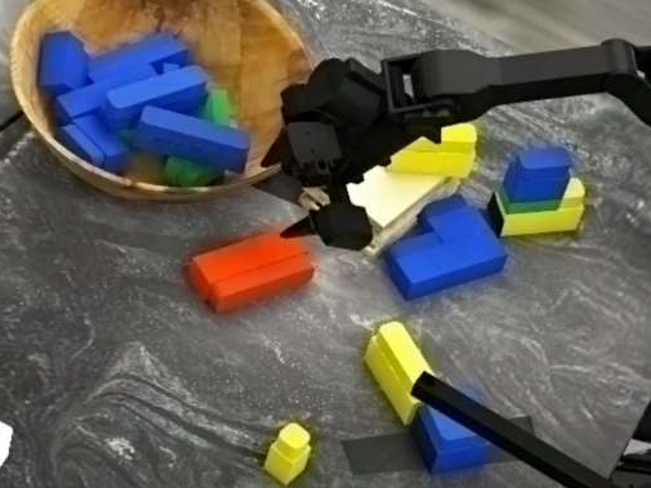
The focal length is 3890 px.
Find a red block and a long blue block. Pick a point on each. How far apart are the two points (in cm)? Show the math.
Red block: at (253, 273), depth ≈ 422.7 cm
Long blue block: at (160, 127), depth ≈ 428.4 cm
Offset in the image plane ≈ 18.8 cm
Depth offset = 428.4 − 422.7 = 5.7 cm
Distance = √(offset in the image plane² + depth offset²) = √(18.8² + 5.7²) = 19.6 cm
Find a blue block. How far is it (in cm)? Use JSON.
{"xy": [68, 50], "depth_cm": 433.8}
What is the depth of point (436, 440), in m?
4.11
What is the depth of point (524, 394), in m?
4.23
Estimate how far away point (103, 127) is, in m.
4.32
